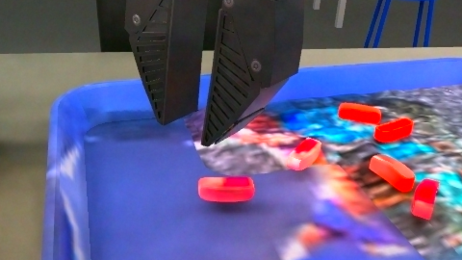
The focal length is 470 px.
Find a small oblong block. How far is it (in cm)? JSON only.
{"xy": [300, 152], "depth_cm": 31.4}
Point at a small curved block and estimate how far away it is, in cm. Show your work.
Position in the image: (219, 191)
Edges: (198, 189), (254, 189)
Apparent span = 254 - 198 = 56 px
True span ≈ 3.3 cm
Depth = focal length × true span / apparent span = 470 × 3.3 / 56 = 27.7 cm
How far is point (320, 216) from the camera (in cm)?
28.7
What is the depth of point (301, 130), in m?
0.368
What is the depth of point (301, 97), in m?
0.417
